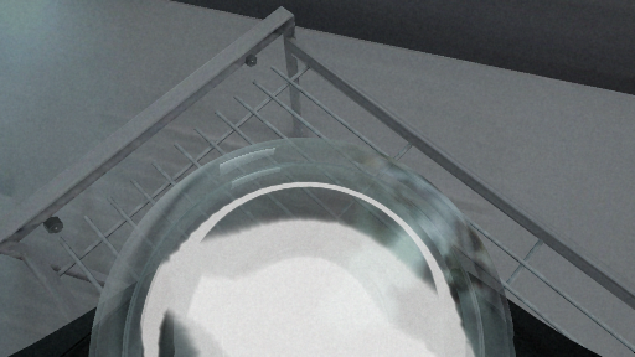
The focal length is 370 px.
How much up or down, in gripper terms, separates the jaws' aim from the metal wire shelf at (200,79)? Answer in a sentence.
Moving 1.8 cm up aligns it.
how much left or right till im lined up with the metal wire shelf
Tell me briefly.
From here, 6.8 cm left.
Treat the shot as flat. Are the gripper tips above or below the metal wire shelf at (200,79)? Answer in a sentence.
The gripper tips appear below the metal wire shelf at (200,79) in the shot.
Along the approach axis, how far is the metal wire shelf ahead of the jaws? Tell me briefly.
About 15.9 cm.
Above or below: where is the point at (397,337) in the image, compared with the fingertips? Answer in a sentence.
The point at (397,337) appears below the fingertips in the image.
